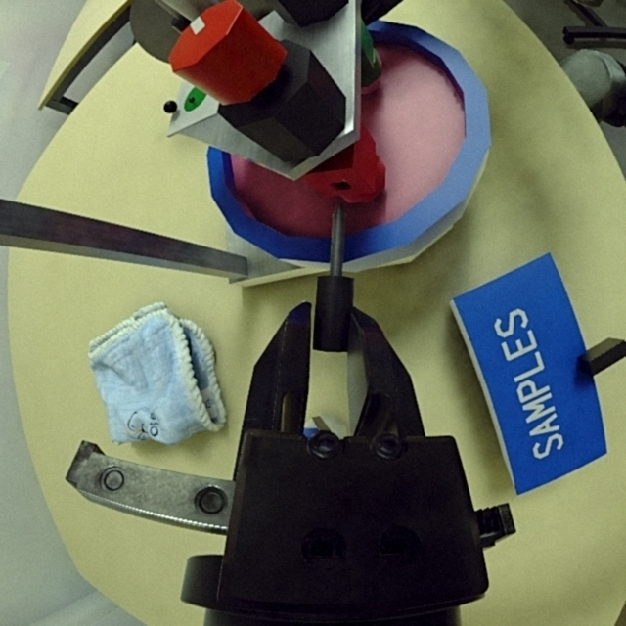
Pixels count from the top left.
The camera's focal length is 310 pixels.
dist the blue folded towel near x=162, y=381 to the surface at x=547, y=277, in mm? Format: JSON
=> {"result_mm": 280}
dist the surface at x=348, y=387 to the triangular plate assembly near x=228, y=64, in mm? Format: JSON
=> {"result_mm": 101}
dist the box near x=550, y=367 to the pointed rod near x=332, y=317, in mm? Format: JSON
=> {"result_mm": 113}
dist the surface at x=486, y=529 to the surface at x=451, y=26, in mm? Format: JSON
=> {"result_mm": 346}
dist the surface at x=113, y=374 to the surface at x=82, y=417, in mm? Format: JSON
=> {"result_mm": 213}
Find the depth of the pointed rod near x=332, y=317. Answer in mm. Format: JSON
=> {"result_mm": 112}
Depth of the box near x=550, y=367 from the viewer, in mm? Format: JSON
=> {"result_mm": 123}
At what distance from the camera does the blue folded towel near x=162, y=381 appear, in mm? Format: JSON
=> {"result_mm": 242}
